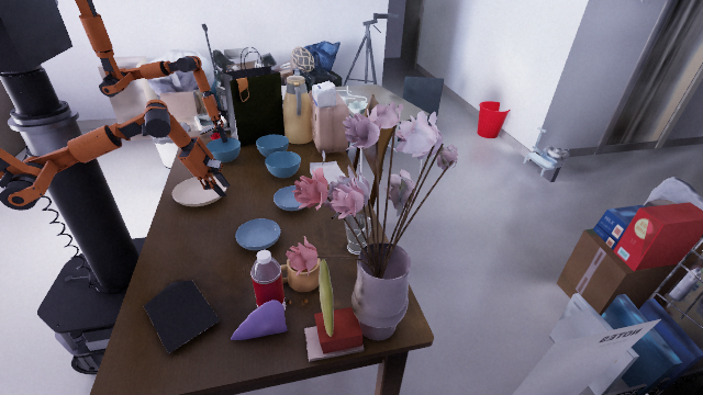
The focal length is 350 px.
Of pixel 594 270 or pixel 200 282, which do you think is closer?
pixel 200 282

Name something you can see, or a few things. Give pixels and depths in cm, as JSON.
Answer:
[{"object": "blue bowl", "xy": [287, 162], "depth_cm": 147.8}, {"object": "blue dish", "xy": [264, 235], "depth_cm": 112.9}, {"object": "yellow thermos jug", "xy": [293, 105], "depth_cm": 156.8}, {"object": "black flat case", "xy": [188, 312], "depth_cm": 86.9}, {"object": "white booklet", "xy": [310, 335], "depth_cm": 83.2}]

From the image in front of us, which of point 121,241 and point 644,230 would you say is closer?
point 121,241

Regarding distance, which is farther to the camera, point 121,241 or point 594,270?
point 594,270

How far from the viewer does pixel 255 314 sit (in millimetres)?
792

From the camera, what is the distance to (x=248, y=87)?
1510mm

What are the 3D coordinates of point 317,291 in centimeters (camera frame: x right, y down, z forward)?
(-9.1, 25.6, 95.4)

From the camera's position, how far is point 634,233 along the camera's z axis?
152.8 cm

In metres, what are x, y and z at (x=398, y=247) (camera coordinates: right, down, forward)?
(0.105, 0.112, 0.784)

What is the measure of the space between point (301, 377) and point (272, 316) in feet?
0.583

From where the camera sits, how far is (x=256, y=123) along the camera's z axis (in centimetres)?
161.6

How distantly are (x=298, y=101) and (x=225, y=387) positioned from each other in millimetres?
1126

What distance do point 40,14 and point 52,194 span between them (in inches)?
20.48

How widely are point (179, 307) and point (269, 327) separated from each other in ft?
0.816

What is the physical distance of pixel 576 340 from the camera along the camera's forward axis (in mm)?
1050

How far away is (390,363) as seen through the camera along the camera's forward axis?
2.854 feet

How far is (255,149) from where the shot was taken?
5.311 ft

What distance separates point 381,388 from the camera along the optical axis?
939 millimetres
